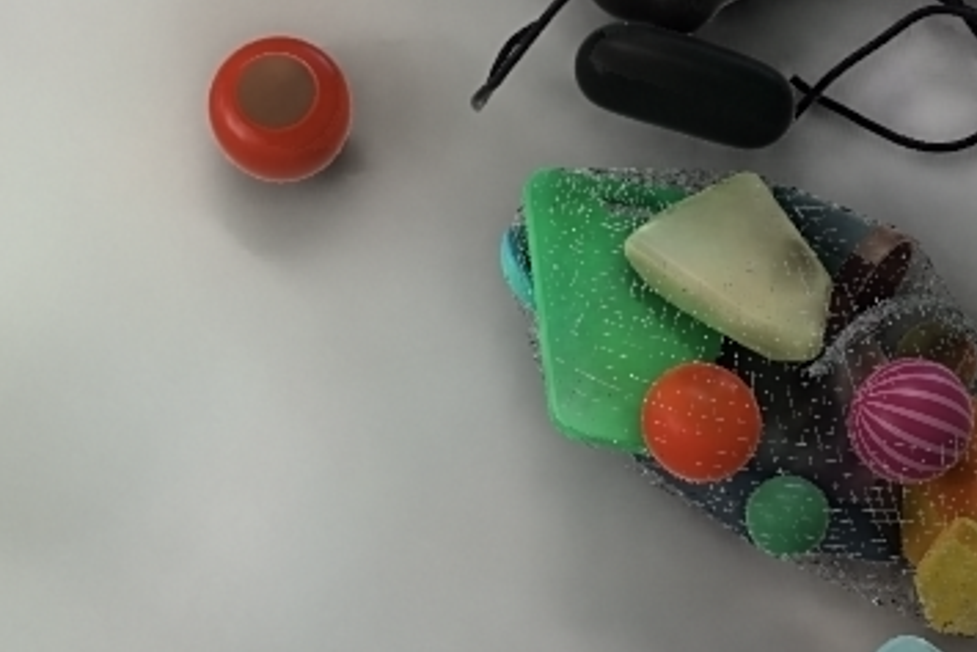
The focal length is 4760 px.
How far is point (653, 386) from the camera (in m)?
1.777
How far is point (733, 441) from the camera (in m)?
1.760
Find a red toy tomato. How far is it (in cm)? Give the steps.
Position in the image: (282, 111)
Edge pixels: (280, 35), (280, 181)
Apparent span = 181 - 35 = 146 px
Actual span ≈ 5.8 cm
Depth = focal length · actual span / apparent span = 4760 · 5.8 / 146 = 189.1 cm
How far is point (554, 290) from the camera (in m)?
1.809
